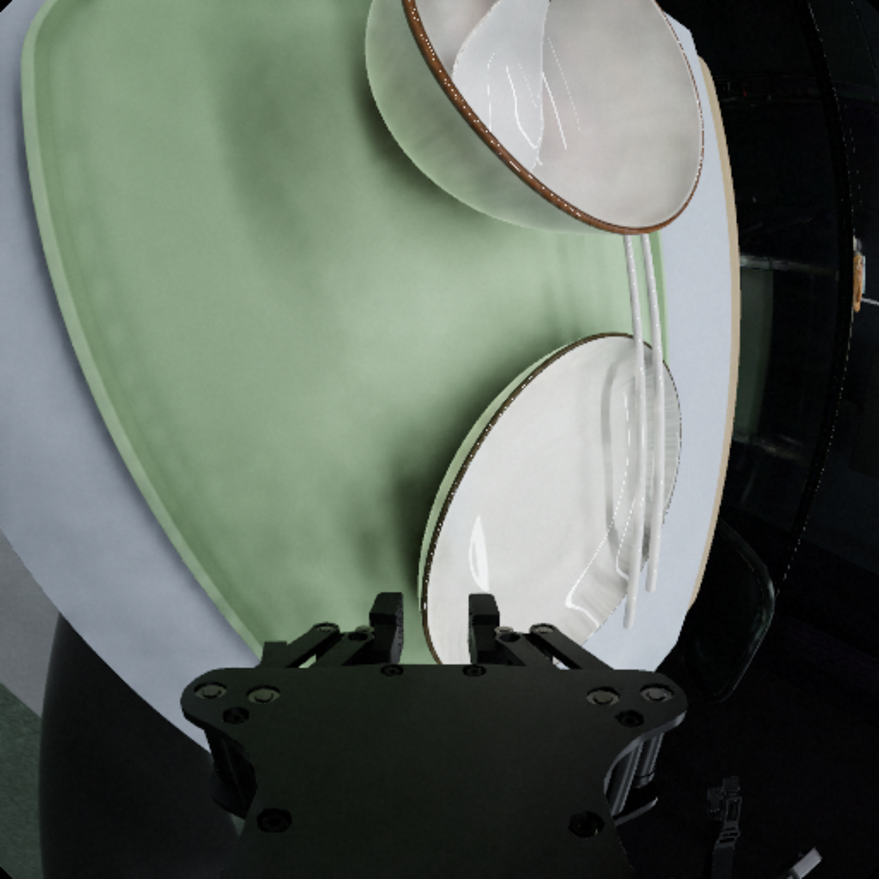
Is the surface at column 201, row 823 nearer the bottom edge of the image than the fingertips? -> yes
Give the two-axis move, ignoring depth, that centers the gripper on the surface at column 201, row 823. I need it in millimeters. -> left: 161, down: 204
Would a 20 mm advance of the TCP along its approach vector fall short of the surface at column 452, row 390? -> yes
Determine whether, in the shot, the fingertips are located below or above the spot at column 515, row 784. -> above
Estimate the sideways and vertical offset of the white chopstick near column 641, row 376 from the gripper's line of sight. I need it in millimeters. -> right: 88, up: 85
